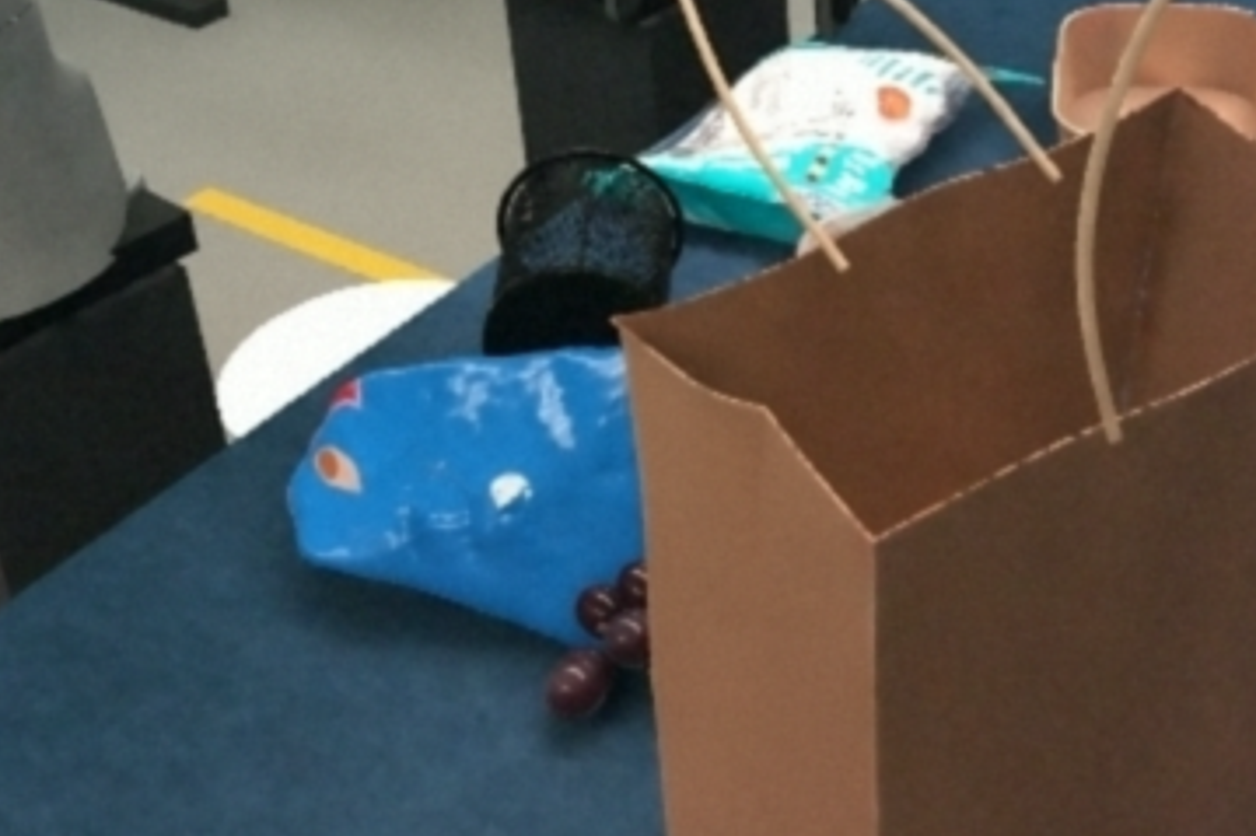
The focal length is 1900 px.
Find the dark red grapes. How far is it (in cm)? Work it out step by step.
Position in the image: (628, 603)
Edge pixels: (581, 720), (637, 560)
Span in the image = √((637 - 581)² + (720 - 560)²) = 170 px
Real span ≈ 6.1 cm
Depth = focal length · real span / span in the image = 1900 · 6.1 / 170 = 68.2 cm
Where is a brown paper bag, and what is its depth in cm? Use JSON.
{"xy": [935, 680], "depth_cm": 45.1}
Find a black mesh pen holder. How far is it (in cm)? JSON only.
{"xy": [554, 320], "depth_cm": 83.6}
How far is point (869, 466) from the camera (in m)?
0.587
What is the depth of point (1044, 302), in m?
0.598
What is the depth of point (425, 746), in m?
0.696
